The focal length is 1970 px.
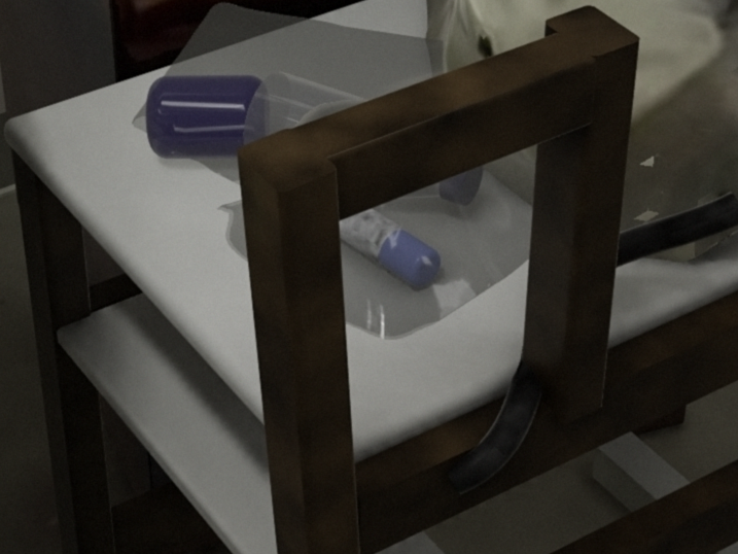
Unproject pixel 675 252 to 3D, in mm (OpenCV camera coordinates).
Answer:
(179, -14, 1155)

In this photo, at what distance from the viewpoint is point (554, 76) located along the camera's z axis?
92.0 cm

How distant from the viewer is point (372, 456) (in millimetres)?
1046

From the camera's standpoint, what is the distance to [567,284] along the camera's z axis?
3.339 feet

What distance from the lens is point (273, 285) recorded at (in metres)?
0.890

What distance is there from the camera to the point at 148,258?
1157 mm

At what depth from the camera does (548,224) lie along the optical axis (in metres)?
1.014

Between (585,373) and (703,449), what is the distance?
2.735 feet

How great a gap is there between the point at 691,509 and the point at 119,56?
522 mm

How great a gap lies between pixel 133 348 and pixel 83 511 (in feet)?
0.611

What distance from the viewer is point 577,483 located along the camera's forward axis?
1.825 m

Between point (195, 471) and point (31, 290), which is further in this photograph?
point (31, 290)

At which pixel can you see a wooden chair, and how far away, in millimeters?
(265, 375), 944 millimeters

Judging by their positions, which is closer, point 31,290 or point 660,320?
point 660,320

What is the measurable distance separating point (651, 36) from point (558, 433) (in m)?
0.244

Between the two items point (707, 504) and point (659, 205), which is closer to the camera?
point (659, 205)

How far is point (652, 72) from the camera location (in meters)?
1.154

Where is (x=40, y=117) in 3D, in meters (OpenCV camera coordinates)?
(-0.213, -0.103, 1.274)
